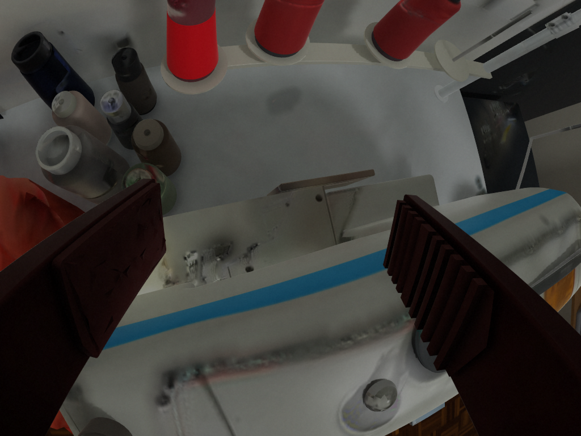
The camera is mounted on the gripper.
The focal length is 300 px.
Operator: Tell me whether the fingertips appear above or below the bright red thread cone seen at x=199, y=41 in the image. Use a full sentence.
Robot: The fingertips appear below the bright red thread cone seen at x=199, y=41 in the image.
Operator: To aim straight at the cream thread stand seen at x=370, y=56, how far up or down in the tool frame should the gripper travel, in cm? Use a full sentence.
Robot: In the tool frame, the up-or-down offset from the tool line to the cream thread stand is 9.6 centimeters up.
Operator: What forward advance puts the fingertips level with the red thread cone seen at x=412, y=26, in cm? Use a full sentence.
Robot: In the gripper's forward direction, the gap from the tips to the red thread cone seen at x=412, y=26 measures 23.2 centimeters.
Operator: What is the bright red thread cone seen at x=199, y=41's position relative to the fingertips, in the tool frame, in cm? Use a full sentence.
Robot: Reaching the bright red thread cone seen at x=199, y=41 means the fingers travel 7.0 centimeters to the left, 8.8 centimeters up and 18.0 centimeters forward.
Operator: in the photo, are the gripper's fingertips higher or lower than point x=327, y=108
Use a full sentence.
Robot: The gripper's fingertips are lower in the photo.
